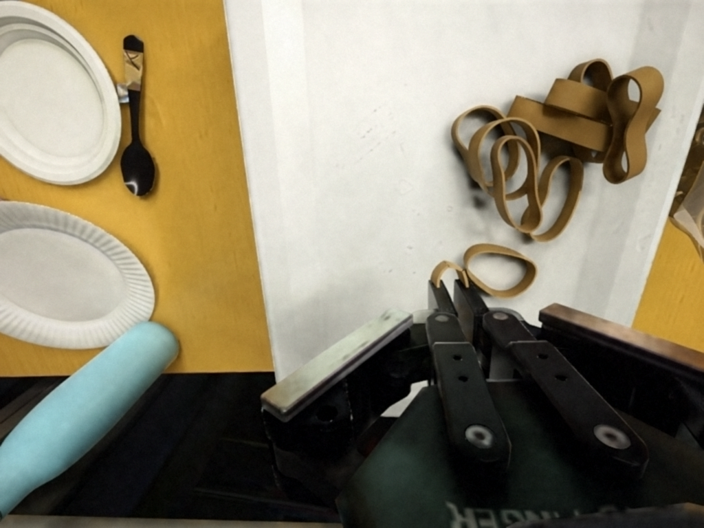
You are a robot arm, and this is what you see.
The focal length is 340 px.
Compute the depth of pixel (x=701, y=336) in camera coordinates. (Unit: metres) About 0.413 meters
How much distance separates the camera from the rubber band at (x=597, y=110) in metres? About 0.179 meters
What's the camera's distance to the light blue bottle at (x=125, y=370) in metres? About 0.381 meters
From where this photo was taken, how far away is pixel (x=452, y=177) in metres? About 0.218 meters
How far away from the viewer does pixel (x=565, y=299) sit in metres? About 0.243 meters
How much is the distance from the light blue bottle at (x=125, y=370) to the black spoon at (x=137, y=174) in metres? About 0.223 meters
